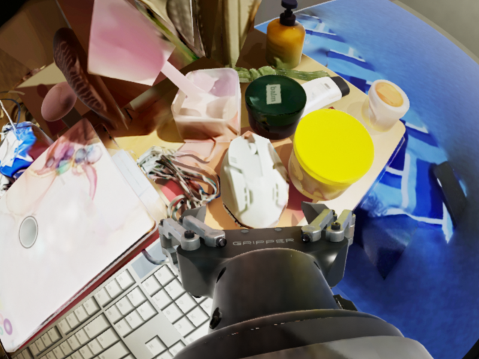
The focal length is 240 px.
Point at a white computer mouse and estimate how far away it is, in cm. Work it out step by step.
Position in the image: (258, 164)
Endpoints: (220, 179), (289, 179)
Apparent span = 289 - 220 = 69 px
True span: about 8.0 cm
Distance from the camera = focal length * true span / apparent span = 240 * 8.0 / 69 = 27.8 cm
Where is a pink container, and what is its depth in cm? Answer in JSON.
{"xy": [216, 106], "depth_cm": 31.8}
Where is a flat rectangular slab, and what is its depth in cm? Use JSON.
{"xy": [83, 238], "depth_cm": 22.7}
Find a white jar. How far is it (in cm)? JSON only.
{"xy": [371, 116], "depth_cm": 32.3}
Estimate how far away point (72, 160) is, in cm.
27.5
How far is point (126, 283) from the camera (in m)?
0.223
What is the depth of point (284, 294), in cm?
6.0
